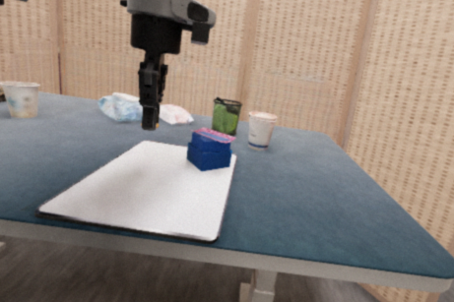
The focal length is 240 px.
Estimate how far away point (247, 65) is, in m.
1.103
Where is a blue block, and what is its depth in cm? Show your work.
Pixel: (219, 155)
Opposite edges: (187, 149), (231, 154)
Apparent size = √((231 - 187)² + (154 - 149)²) = 44 px
Physical size ≈ 9.0 cm
Depth = focal length · physical size / apparent size = 240 · 9.0 / 44 = 49.1 cm
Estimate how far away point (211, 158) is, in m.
0.461
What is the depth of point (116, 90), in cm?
130.2
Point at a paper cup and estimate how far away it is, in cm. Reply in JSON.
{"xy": [23, 93], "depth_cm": 59.8}
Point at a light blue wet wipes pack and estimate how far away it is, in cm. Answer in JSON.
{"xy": [131, 105], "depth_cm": 73.5}
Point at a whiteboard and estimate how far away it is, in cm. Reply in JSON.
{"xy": [165, 185], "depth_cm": 39.0}
